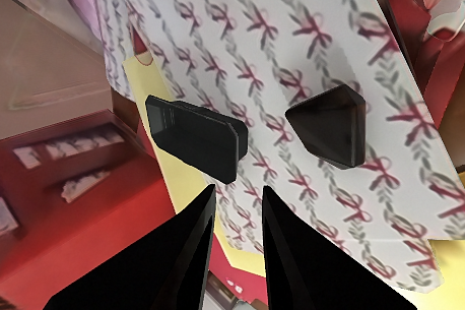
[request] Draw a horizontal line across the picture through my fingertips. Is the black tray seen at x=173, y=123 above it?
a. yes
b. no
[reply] a
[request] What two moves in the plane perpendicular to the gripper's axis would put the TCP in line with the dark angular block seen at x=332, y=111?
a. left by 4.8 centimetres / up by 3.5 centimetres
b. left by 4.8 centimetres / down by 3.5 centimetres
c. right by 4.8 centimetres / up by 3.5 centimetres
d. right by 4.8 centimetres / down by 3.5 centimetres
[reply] c
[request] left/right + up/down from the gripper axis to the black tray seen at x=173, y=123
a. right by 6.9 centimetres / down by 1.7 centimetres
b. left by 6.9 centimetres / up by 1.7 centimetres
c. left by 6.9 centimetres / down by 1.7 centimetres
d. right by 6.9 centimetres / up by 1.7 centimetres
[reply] c
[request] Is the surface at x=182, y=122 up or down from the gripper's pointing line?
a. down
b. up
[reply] a
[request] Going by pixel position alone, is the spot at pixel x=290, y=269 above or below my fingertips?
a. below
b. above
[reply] a
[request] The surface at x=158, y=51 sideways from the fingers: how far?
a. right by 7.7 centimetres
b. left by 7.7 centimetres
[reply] b
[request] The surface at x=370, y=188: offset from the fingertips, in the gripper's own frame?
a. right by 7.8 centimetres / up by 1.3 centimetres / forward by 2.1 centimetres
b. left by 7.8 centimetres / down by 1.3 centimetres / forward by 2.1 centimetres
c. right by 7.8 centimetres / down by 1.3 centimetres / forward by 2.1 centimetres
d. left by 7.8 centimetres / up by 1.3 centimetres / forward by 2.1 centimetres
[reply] c
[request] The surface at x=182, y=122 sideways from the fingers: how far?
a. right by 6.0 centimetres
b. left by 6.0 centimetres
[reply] b
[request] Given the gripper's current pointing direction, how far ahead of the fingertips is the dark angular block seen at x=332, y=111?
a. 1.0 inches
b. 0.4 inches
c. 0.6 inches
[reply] a
